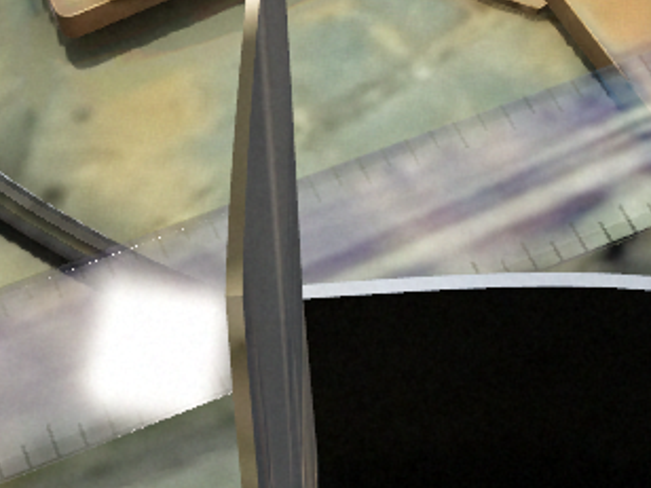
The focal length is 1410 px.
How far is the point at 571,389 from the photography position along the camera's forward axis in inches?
7.78

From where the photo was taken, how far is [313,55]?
0.294 m

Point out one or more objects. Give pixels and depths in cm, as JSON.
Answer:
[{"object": "clear plastic ruler", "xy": [561, 138], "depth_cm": 26.7}]

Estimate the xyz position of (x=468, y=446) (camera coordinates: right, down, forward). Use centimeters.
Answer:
(2.3, 3.2, 22.0)

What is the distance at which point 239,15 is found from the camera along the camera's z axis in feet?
0.984

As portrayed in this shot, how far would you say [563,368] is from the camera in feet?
0.627

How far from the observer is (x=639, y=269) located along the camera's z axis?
0.264 m

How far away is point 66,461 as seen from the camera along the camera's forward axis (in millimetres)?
246

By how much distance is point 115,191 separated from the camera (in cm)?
27.7

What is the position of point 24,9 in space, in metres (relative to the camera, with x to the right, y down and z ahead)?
(-0.063, -0.049, 0.302)

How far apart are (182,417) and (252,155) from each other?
16.8 centimetres

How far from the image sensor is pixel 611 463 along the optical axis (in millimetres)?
222
